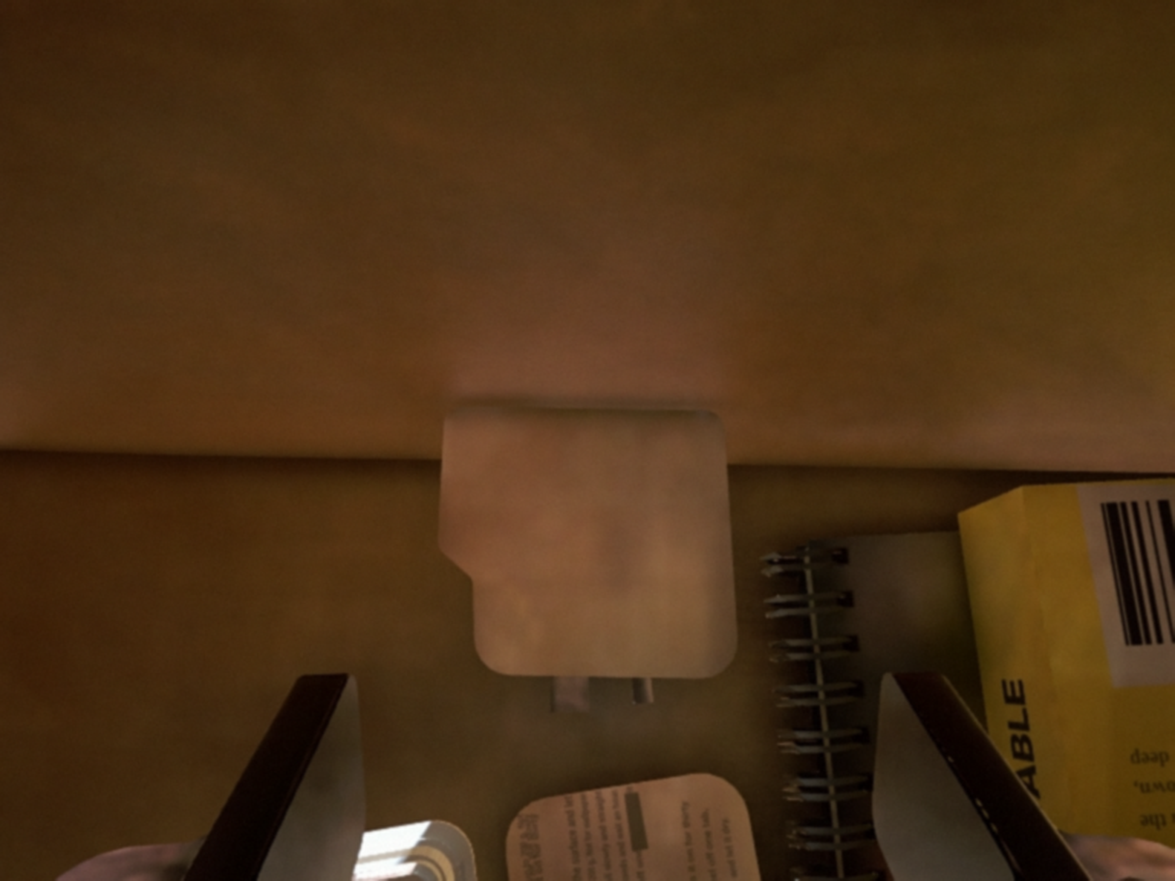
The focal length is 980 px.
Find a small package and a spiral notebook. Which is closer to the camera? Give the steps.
Small package: at (563, 537), depth ≈ 16.1 cm
Spiral notebook: at (911, 607), depth ≈ 19.1 cm
Depths: 16.1 < 19.1
Answer: small package
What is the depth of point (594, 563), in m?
0.160
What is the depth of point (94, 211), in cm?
10.4
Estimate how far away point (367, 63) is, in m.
0.079
